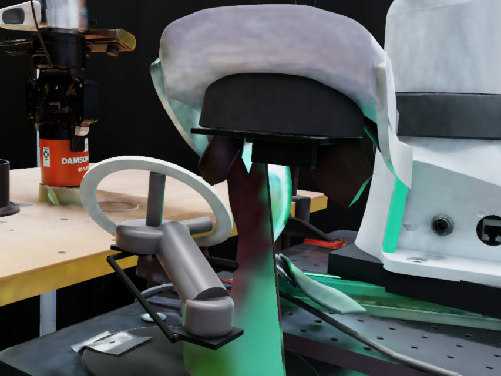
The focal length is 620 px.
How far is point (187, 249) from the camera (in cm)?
34.8
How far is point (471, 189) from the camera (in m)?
0.473
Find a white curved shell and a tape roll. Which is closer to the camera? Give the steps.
White curved shell: pixel (245, 69), depth ~ 41.8 cm
Tape roll: pixel (54, 192), depth ~ 90.7 cm
Depths: 41.8 < 90.7
Closer to the camera: white curved shell
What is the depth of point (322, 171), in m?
0.420
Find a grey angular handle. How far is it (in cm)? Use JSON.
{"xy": [207, 293], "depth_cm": 32.4}
